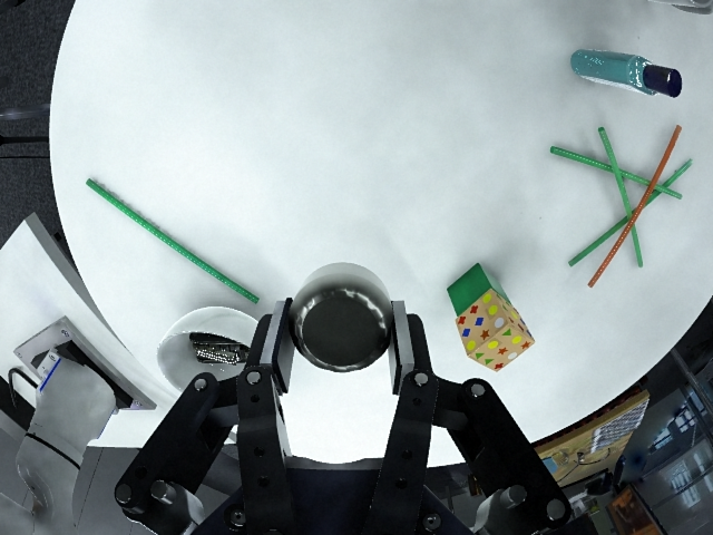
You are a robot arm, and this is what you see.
Query: Tell me the distance from the camera to the small teal bottle at (597, 61). I need it in cm. Just the number.
Result: 19.3
Query: What's the length of the vector from the green cube at (469, 287) to the small teal bottle at (597, 61) in cm? Just the number.
Result: 26.6
Query: What's the z-distance of the green cube at (469, 287) from the camera in cm? Just the number.
Result: 35.0
Query: Of point (156, 339) and the green stick at (110, 200), which has the smaller depth?
Result: green stick at (110, 200)
Query: distance between point (156, 339) and the green stick at (110, 200) in cm? Just the number.
Result: 22.5
